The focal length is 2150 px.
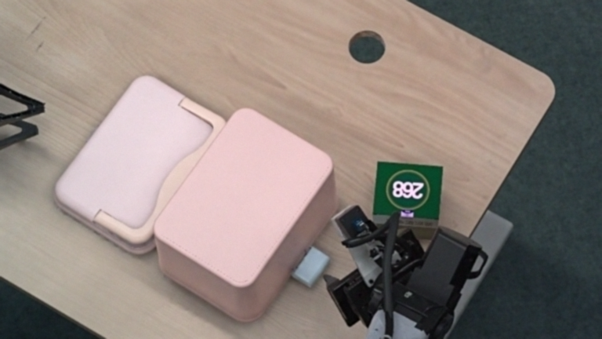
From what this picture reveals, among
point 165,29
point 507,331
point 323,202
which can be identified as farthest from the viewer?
point 507,331

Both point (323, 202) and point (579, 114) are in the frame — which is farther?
point (579, 114)

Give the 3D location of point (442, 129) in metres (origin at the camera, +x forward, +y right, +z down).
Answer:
(2.808, 0.185, -0.053)

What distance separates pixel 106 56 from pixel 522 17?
3.013ft

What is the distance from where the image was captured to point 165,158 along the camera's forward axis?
9.111 ft

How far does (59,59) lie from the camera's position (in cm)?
286.8

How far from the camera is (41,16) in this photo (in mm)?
2893

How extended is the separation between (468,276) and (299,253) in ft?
1.032

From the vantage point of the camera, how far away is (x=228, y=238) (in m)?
2.625

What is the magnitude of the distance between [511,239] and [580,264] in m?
0.114

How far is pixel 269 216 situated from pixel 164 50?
34.8 centimetres

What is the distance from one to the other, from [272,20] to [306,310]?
41.2 cm

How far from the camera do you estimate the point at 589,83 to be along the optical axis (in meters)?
3.486

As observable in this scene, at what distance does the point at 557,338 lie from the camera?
130.83 inches

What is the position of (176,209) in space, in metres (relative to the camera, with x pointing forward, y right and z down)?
(2.642, -0.153, 0.050)

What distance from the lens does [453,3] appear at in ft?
11.646

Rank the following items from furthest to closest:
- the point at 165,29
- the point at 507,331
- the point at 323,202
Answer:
the point at 507,331 > the point at 165,29 > the point at 323,202

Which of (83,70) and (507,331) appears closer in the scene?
(83,70)

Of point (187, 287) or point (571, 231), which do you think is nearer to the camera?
point (187, 287)

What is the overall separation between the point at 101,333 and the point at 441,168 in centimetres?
47.7

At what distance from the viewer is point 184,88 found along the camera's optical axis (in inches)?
111.98

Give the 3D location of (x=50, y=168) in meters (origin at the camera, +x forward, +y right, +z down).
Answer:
(2.808, -0.327, -0.002)

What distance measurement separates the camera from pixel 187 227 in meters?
2.633
